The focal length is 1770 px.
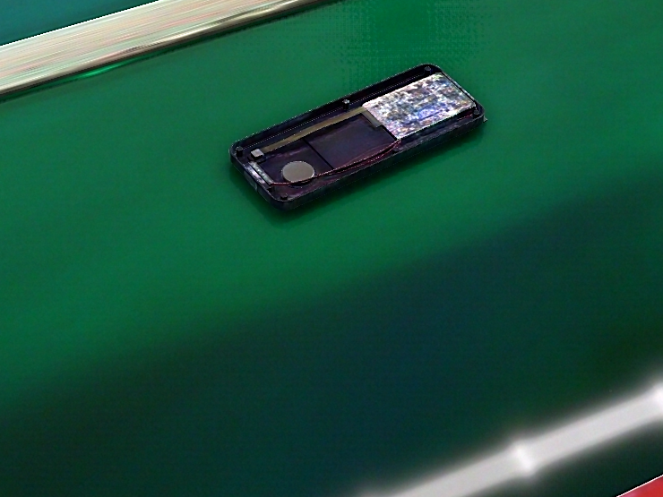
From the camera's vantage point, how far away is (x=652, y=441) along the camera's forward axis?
81.6 centimetres

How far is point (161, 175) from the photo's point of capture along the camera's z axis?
94.0 centimetres

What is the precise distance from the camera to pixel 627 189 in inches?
36.95

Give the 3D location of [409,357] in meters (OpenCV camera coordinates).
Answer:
(0.037, 0.052, 0.850)

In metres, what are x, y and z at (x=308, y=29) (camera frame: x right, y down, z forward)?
(-0.013, -0.127, 1.032)

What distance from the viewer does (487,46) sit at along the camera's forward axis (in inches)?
40.31

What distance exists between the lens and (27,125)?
3.171ft

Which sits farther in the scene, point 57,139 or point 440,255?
point 57,139

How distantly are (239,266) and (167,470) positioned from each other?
0.134 metres

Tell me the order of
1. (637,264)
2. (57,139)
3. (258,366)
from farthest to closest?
(57,139), (637,264), (258,366)

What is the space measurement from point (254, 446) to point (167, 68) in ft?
0.918

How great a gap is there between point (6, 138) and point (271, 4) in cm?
18.3

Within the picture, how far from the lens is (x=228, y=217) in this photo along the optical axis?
0.918m

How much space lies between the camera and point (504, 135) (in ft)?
3.175

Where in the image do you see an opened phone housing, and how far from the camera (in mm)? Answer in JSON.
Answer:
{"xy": [301, 159], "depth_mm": 943}

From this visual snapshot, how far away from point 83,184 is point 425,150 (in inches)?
7.23

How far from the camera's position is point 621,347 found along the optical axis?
85.7 centimetres
